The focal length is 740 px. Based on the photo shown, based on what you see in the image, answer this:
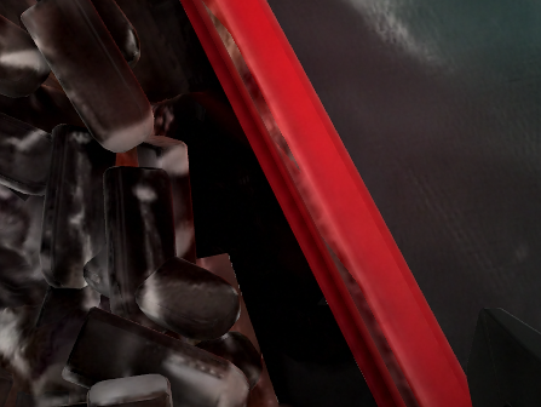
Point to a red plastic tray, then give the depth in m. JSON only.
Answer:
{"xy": [308, 173], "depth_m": 0.170}

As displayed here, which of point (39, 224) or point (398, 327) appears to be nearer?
point (398, 327)

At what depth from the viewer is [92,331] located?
0.568ft

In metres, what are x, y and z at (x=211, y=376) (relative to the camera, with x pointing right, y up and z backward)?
(-0.014, -0.041, -0.178)

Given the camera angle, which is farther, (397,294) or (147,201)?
(147,201)

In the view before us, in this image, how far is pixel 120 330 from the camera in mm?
175

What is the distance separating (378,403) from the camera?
8.37 inches

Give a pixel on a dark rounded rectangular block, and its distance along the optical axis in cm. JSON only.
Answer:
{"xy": [93, 73], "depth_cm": 19.1}

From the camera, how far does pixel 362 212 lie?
16.6cm

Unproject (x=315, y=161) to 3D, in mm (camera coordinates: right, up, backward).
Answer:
(10, 10, -170)

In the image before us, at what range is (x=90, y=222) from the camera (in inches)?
7.77

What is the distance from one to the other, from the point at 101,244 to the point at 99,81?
0.043 meters

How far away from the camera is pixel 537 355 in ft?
0.311

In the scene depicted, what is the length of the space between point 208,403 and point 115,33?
10.3 cm

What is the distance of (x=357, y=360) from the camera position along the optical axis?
21.6 cm

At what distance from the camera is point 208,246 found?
223 millimetres

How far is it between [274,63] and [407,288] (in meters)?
0.061

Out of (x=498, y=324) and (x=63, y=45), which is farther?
(x=63, y=45)

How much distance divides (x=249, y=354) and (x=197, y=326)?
1.9 centimetres
